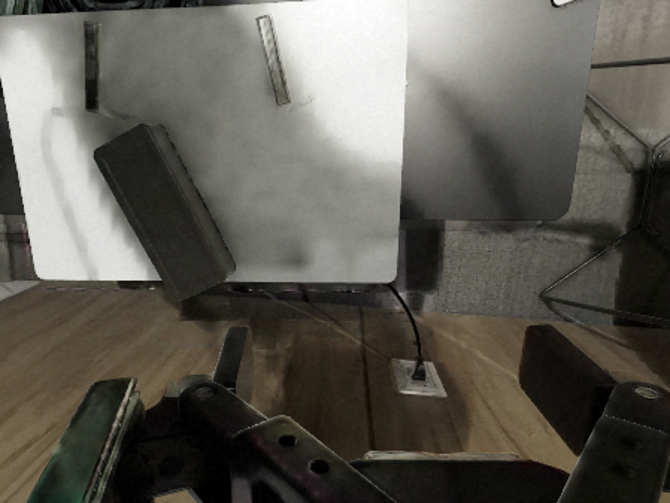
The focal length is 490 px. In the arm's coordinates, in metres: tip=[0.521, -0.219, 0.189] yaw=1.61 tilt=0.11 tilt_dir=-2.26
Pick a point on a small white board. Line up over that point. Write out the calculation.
Small white board: at (317, 202)
Going straight down, the gripper lands at: (358, 230)
Gap right in the image ~ -0.031 m
Gap up in the image ~ 0.022 m
Image right, in the arm's axes = (cos(yaw), sin(yaw)) = (cos(1.61), sin(1.61)) = (-0.039, 0.999)
Image up, in the arm's axes = (-sin(yaw), cos(yaw)) = (-0.999, -0.039)
Move = gap right * image right + gap up * image up = -0.031 * (-0.039, 0.999) + 0.022 * (-0.999, -0.039) = (-0.021, -0.032) m
Goal = tip + move = (0.521, -0.219) + (-0.021, -0.032) = (0.500, -0.251) m
Distance to move = sqrt((-0.021)**2 + (-0.032)**2) = 0.038 m
Lined up already (within 0.02 m)? 0.038 >= 0.02, so no
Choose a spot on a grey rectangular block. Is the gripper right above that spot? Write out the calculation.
Grey rectangular block: at (173, 206)
Going straight down, the gripper lands at: (358, 230)
Gap right in the image ~ -0.134 m
Gap up in the image ~ 0.021 m
Image right, in the arm's axes = (cos(yaw), sin(yaw)) = (cos(1.61), sin(1.61)) = (-0.039, 0.999)
Image up, in the arm's axes = (-sin(yaw), cos(yaw)) = (-0.999, -0.039)
Move = gap right * image right + gap up * image up = -0.134 * (-0.039, 0.999) + 0.021 * (-0.999, -0.039) = (-0.016, -0.135) m
Goal = tip + move = (0.521, -0.219) + (-0.016, -0.135) = (0.505, -0.354) m
Distance to move = sqrt((-0.016)**2 + (-0.135)**2) = 0.136 m
Lined up (within 0.02 m)? 0.136 >= 0.02, so no
